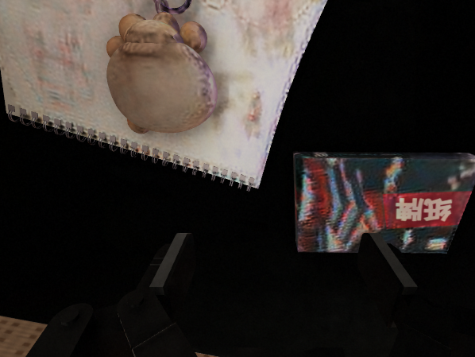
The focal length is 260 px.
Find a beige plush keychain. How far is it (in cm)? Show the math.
Location: (184, 87)
Opposite edges: (106, 78), (203, 58)
Size in the image = sqrt((203 - 106)^2 + (78 - 58)^2) = 99 px
True size: about 6.0 cm
Depth = focal length * true size / size in the image = 260 * 6.0 / 99 = 15.8 cm
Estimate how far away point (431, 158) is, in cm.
20.7
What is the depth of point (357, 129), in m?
0.21
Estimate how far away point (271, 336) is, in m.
0.33
